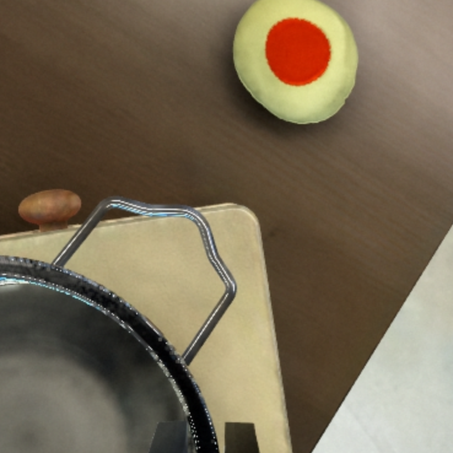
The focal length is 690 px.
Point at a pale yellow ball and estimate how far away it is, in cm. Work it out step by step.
Position in the image: (302, 74)
Edges: (249, 8), (344, 104)
Size in pixels = sqrt((344 - 249)^2 + (104 - 8)^2) = 135 px
Physical size: about 5.7 cm
Distance from the camera = focal length * physical size / size in pixels = 690 * 5.7 / 135 = 29.1 cm
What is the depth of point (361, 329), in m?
0.32
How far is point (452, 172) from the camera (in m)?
0.32
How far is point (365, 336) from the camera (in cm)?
31.9
